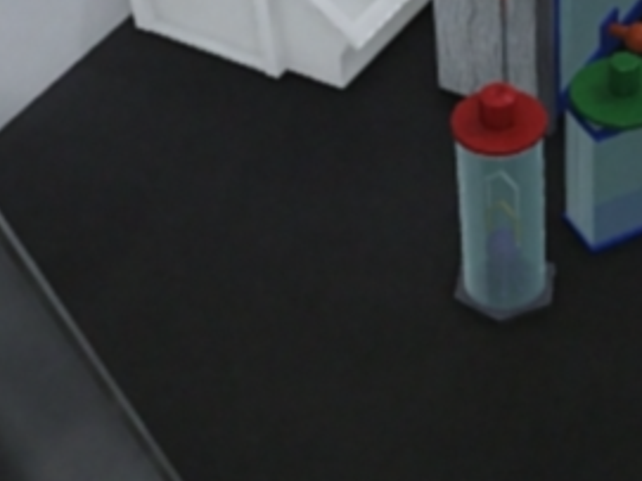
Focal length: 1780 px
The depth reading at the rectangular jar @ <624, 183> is 1.150 m.
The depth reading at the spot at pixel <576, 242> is 1.190 m.
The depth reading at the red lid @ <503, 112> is 1.048 m.
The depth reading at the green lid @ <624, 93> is 1.111 m.
